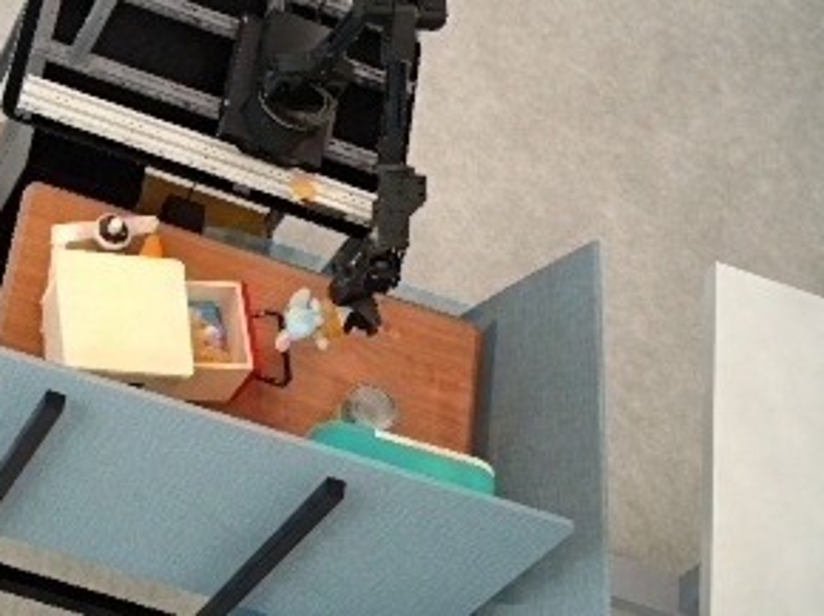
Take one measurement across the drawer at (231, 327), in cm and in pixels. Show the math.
Actual size ≈ 13.8 cm
Edge pixels: (231, 281), (231, 399)
Size in the image = 399 - 281 = 118 px
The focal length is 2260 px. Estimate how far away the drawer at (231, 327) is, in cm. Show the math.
Distance from the camera = focal length · actual size / size in the image = 2260 · 13.8 / 118 = 264.3 cm
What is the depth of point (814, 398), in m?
2.839
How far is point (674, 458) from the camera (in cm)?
363.7
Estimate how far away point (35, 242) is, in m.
2.678
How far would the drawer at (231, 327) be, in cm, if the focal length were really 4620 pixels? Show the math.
Distance from the camera = focal length · actual size / size in the image = 4620 · 13.8 / 118 = 540.3 cm
